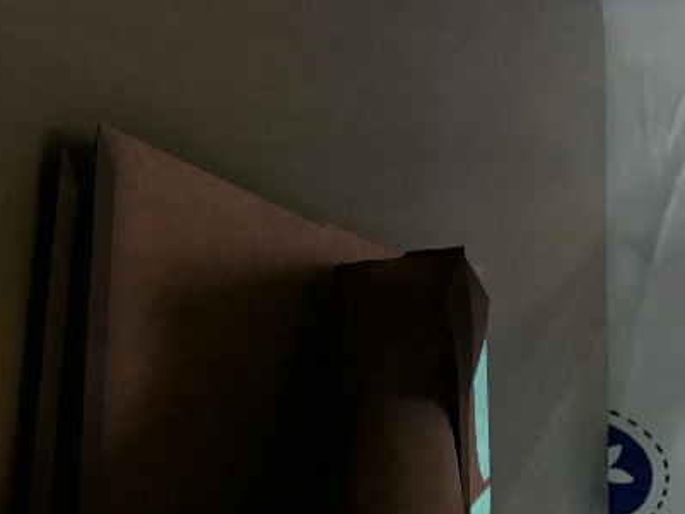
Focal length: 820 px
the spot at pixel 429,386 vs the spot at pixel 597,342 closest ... the spot at pixel 429,386
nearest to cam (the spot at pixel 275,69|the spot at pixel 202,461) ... the spot at pixel 202,461
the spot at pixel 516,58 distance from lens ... 37.6 cm
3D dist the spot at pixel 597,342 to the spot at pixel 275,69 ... 55.0 cm
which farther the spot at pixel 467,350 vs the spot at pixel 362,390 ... the spot at pixel 362,390
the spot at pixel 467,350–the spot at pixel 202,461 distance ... 5.0 cm
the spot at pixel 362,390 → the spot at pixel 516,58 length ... 27.2 cm
